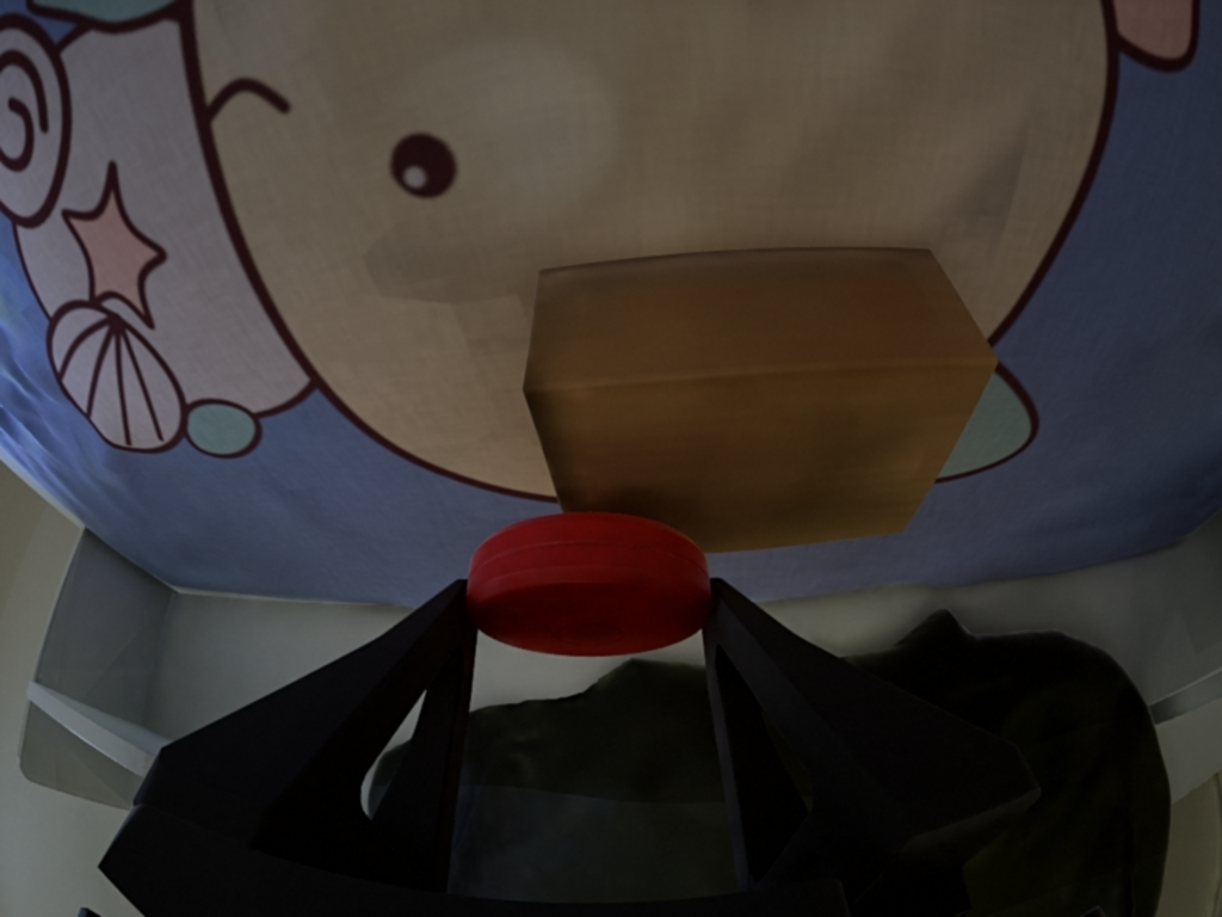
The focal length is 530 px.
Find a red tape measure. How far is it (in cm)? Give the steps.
Pixel: (662, 598)
Opposite edges: (467, 584), (710, 584)
Span in the image = 710 − 467 = 243 px
True span ≈ 4.6 cm
Depth = focal length × true span / span in the image = 530 × 4.6 / 243 = 10.0 cm
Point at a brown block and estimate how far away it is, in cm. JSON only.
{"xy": [647, 418], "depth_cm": 9.1}
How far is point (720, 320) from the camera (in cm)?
8.9
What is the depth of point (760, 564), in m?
0.21
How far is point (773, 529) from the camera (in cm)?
12.1
